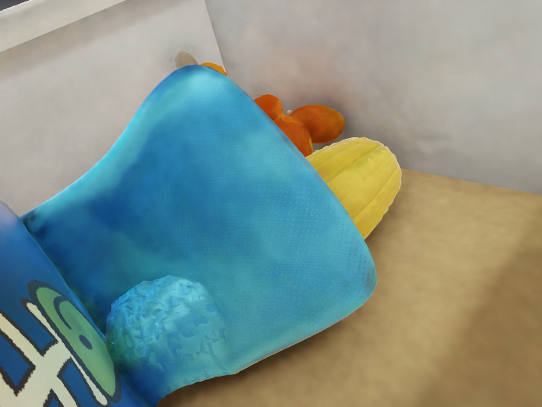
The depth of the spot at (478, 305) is eight centimetres.
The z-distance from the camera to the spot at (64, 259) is seven centimetres.
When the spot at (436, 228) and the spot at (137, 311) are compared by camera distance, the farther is the spot at (436, 228).
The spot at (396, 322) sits eight centimetres from the camera.
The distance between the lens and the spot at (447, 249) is nine centimetres.
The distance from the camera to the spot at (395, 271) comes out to nine centimetres.
